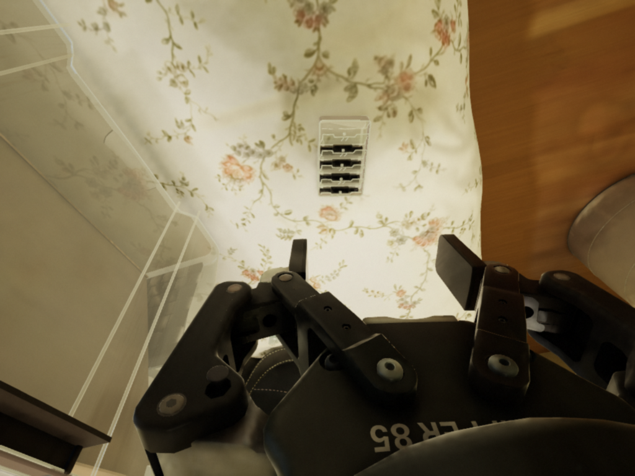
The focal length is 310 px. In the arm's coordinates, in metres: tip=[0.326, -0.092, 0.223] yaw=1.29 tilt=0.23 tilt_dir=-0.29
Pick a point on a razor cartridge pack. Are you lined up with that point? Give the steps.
Razor cartridge pack: pixel (345, 165)
Where the gripper would land: (345, 150)
Gap right in the image ≈ 0.000 m
Gap up in the image ≈ -0.014 m
Image right, in the arm's axes = (cos(yaw), sin(yaw)) = (cos(1.29), sin(1.29)) = (0.277, 0.961)
Image up, in the arm's axes = (-sin(yaw), cos(yaw)) = (-0.961, 0.277)
Move = gap right × image right + gap up × image up = 0.000 × (0.277, 0.961) + (-0.014) × (-0.961, 0.277) = (0.013, -0.004) m
New position = tip + move = (0.326, -0.092) + (0.013, -0.004) = (0.339, -0.096) m
Distance to move = √(0.013² + (-0.004)²) = 0.014 m
Lined up (within 0.02 m)? 0.014 < 0.02, so yes
